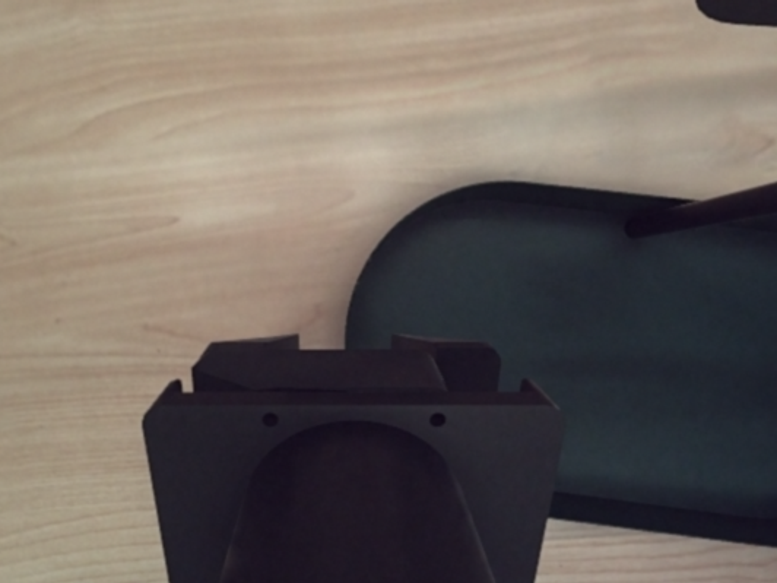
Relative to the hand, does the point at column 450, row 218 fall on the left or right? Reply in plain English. To center on the point at column 450, row 218, the arm must translate right.
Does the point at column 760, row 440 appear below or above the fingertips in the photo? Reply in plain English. In the photo, the point at column 760, row 440 is below the fingertips.
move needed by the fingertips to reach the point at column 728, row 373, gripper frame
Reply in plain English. For the tool tip to get to the point at column 728, row 373, move it 0.204 m right, 0.019 m down and 0.007 m forward.
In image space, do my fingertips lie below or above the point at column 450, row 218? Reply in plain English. In the photo, the fingertips are below the point at column 450, row 218.
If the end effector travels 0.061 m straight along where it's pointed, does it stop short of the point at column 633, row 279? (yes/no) No.
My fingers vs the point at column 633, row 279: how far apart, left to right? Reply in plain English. The side-to-side move that centers the gripper on the point at column 633, row 279 is 0.155 m right.
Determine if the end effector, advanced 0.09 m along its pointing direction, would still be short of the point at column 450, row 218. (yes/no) No.
